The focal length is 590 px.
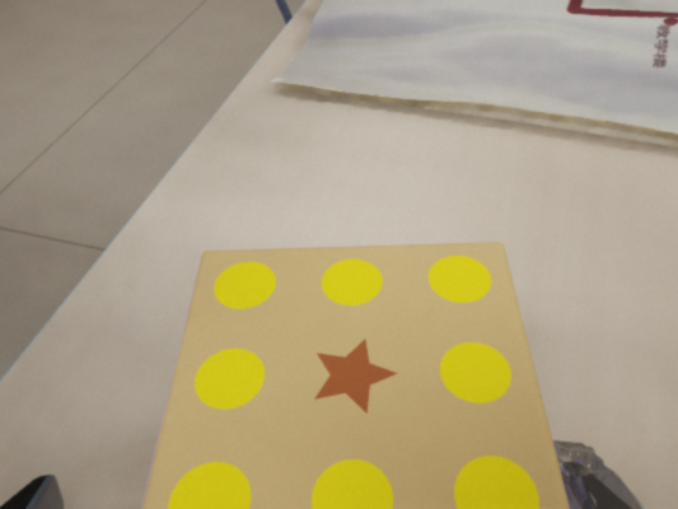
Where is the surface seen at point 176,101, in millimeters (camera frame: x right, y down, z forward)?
(-457, -431, 1666)

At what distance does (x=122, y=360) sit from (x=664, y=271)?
159mm

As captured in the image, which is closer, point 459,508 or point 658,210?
point 459,508

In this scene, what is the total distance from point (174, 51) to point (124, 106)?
31.7 centimetres

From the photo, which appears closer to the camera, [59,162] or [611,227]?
[611,227]

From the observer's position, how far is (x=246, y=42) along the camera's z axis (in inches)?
74.26

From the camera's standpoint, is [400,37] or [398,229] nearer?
[398,229]

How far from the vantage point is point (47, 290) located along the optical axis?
1.20 meters

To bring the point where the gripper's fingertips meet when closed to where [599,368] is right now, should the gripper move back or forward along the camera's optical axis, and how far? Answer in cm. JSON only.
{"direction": "forward", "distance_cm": 4.9}

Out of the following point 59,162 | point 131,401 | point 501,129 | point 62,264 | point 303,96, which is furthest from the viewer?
point 59,162

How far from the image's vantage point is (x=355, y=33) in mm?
266

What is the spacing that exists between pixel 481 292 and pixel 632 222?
0.378 ft

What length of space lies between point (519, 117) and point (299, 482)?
0.19 meters

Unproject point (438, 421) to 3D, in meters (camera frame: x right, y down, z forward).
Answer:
(0.014, 0.024, 0.083)

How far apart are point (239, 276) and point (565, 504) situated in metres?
0.06

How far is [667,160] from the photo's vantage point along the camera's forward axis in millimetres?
208

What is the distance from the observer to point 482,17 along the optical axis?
245 mm

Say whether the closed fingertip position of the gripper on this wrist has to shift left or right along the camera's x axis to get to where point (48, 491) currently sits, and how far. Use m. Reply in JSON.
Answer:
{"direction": "left", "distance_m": 0.043}

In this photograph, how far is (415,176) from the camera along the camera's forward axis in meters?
0.21

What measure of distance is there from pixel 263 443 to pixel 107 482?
76 millimetres

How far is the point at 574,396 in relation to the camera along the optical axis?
0.15 meters

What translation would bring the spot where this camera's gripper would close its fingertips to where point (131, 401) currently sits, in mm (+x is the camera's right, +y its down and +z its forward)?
(-49, -2, 51)

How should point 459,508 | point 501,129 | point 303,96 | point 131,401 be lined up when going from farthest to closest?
1. point 303,96
2. point 501,129
3. point 131,401
4. point 459,508

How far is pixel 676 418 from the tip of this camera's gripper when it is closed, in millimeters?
95

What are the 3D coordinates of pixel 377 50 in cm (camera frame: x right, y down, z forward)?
(1.7, -8.9, 25.5)

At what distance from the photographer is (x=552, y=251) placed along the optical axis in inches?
7.13

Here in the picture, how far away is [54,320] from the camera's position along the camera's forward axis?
17.4cm
